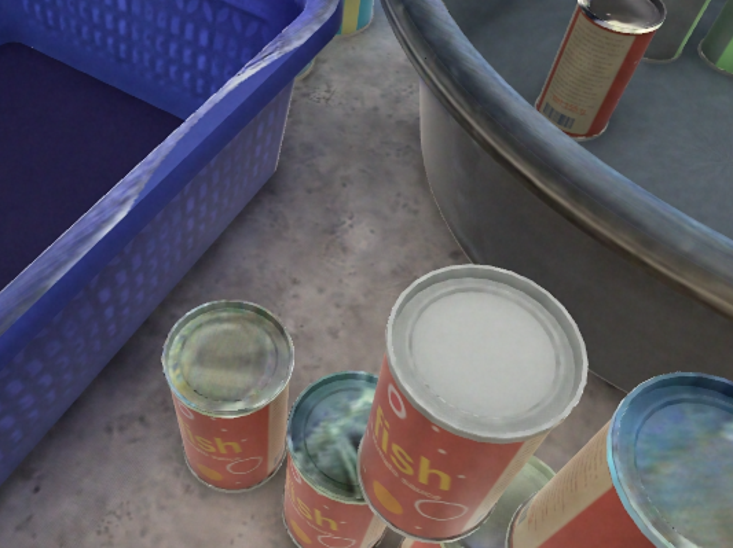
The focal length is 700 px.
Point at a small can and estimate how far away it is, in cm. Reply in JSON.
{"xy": [239, 396], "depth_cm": 26.5}
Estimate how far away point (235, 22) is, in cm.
40.9
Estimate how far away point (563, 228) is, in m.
0.304
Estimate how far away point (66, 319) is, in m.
0.296
